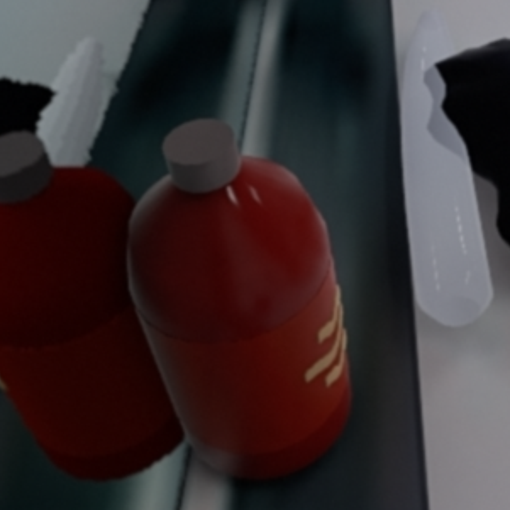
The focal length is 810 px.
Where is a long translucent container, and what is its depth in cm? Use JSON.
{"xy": [448, 183], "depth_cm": 55.6}
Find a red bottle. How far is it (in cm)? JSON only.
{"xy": [239, 366], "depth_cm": 37.0}
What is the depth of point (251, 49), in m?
0.757
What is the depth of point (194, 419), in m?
0.412
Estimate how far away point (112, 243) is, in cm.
36.2
